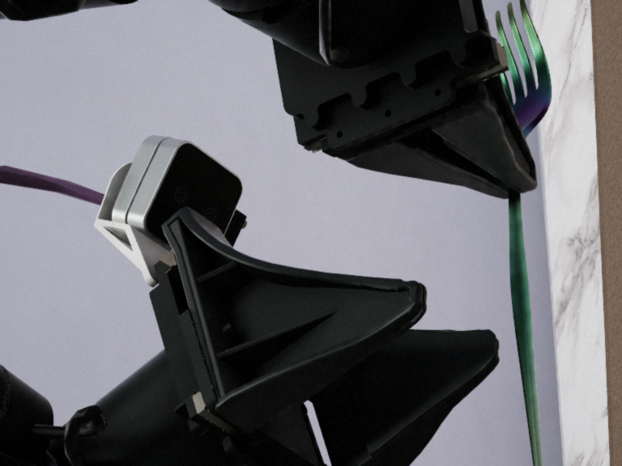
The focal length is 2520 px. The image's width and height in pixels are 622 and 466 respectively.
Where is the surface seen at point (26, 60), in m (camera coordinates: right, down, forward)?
(-0.195, -0.118, 1.726)

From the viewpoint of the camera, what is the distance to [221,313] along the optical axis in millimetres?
943

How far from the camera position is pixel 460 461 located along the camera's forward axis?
5.155 feet

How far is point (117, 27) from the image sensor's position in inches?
69.13

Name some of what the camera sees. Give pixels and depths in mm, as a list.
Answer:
- rainbow fork (515, 269): 900 mm

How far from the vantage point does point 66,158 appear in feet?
5.505

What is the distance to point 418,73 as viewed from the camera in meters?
0.847

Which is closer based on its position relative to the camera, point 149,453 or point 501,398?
point 149,453

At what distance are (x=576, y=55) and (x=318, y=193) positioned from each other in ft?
0.689

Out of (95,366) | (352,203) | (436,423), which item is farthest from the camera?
(352,203)

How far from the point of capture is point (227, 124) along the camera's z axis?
1.717 metres

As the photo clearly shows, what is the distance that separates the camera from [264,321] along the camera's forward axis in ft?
3.069

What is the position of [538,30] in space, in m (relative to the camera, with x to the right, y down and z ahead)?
(0.154, -0.137, 1.704)

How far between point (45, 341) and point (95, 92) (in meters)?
0.212

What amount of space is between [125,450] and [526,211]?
30.98 inches

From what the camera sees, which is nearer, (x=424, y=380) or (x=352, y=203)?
(x=424, y=380)

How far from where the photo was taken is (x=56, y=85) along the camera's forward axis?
171.6 cm

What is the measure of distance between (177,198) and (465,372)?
0.150 metres
